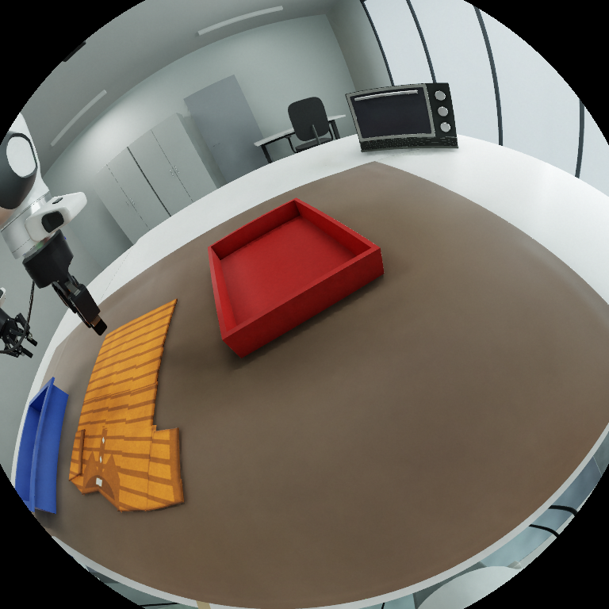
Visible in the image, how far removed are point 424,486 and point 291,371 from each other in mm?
178

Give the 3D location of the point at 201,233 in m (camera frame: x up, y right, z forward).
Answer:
(0.222, -0.324, 0.671)

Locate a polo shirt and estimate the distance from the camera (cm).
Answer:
(124, 476), 19.9 cm

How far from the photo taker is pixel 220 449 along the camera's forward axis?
0.211 m

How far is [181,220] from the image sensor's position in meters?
0.936

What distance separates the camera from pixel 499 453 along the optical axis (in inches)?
4.77

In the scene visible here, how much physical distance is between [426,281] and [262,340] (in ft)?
0.709

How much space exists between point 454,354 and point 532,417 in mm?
106

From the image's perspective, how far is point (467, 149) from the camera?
1.791ft

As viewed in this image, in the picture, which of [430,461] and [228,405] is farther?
[228,405]

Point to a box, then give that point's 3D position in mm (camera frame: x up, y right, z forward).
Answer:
(250, 293), at (18, -85, 364)

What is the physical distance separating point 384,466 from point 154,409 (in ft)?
1.002

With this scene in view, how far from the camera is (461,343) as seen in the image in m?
0.201

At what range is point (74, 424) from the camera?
1.001 feet

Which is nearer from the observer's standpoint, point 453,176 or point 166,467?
point 166,467

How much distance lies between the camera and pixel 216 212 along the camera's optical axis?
2.533 feet

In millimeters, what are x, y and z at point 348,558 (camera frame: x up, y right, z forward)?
(-203, 35, 107)

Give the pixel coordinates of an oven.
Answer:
(389, 128)

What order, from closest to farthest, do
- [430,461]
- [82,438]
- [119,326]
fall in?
[430,461], [82,438], [119,326]

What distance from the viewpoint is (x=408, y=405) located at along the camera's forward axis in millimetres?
185

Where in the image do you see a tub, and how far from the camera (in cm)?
[54,400], 33.0 cm
